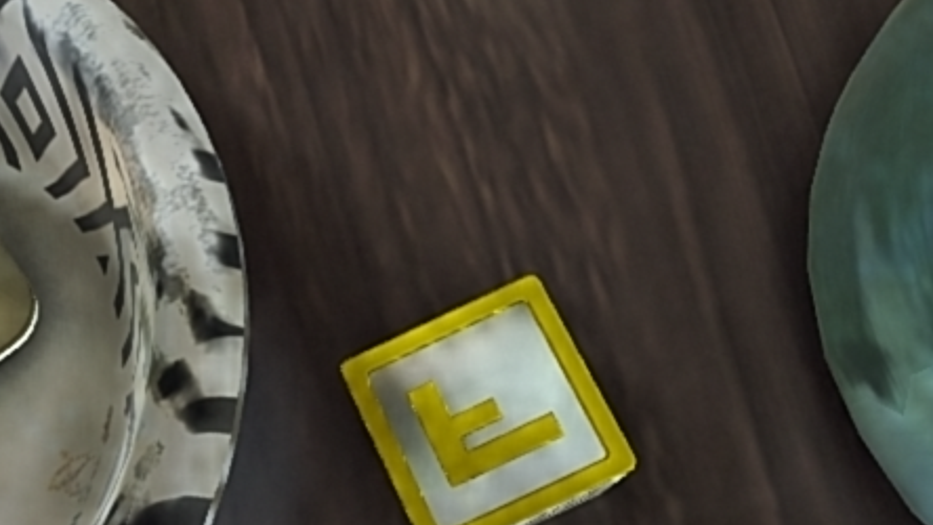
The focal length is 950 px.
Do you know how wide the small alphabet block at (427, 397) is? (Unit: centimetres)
2.9 cm.
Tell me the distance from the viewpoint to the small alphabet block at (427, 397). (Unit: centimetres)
12.6 cm.
